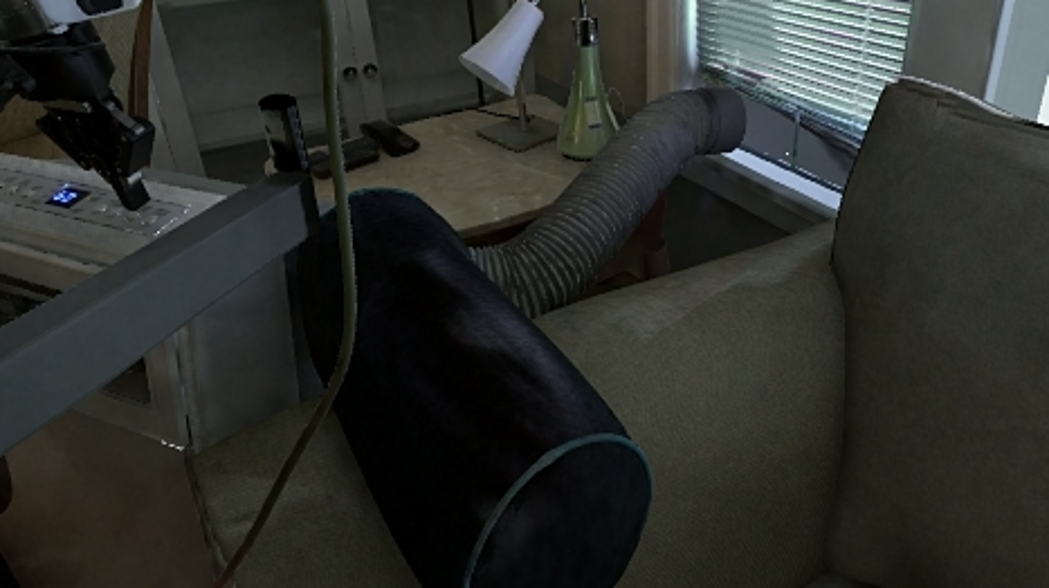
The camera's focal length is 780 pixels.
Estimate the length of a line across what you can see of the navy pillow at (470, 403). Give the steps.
True span: about 15.8 cm
Endpoints: (366, 481), (552, 342)
Apparent span = sqrt((552 - 366)^2 + (481 - 342)^2) = 232 px
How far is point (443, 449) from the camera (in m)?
0.483
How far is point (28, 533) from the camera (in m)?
0.943
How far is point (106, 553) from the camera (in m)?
0.870
